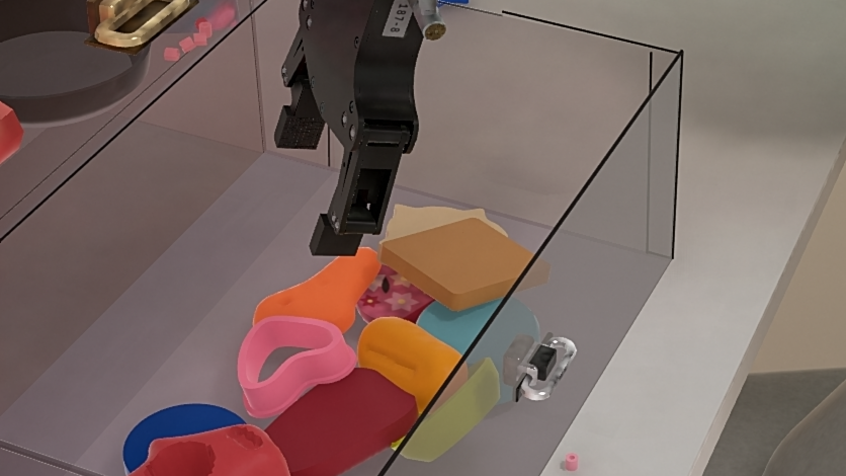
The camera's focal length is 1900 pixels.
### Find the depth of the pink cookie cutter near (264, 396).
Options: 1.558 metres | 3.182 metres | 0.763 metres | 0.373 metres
0.763 metres

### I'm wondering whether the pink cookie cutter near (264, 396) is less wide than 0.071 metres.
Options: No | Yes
Yes

